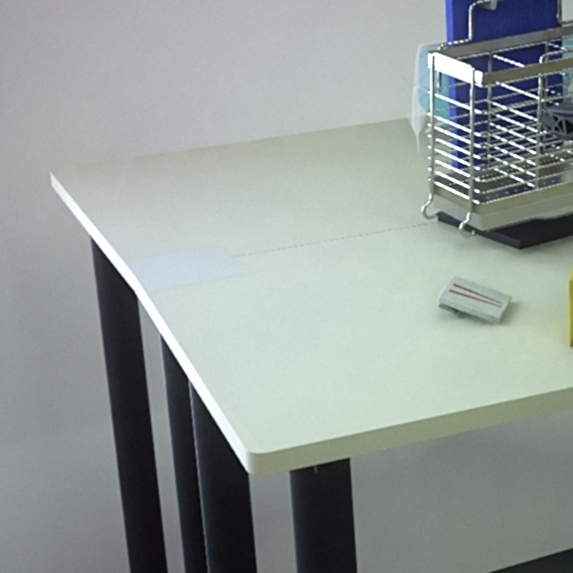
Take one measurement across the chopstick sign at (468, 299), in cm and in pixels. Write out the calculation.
Actual size ≈ 4.9 cm
Edge pixels: (442, 291), (503, 312)
Size in pixels = √((503 − 442)² + (312 − 291)²) = 65 px
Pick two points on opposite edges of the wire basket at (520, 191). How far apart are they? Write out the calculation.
Actual size ≈ 16.4 cm
Edge pixels: (502, 37), (543, 218)
Size in pixels = √((543 − 502)² + (218 − 37)²) = 186 px
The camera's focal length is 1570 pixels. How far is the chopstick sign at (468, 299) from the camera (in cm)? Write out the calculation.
Depth = focal length × actual size ÷ size in pixels = 1570 × 4.9 ÷ 65 = 118.4 cm
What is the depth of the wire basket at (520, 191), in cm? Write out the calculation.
Depth = focal length × actual size ÷ size in pixels = 1570 × 16.4 ÷ 186 = 138.4 cm
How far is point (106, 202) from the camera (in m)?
1.573
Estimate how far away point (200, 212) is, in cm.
152.2
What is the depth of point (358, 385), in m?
1.096
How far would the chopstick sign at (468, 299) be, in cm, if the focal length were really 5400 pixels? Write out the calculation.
Depth = focal length × actual size ÷ size in pixels = 5400 × 4.9 ÷ 65 = 407.1 cm
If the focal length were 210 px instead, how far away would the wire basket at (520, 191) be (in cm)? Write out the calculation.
Depth = focal length × actual size ÷ size in pixels = 210 × 16.4 ÷ 186 = 18.5 cm
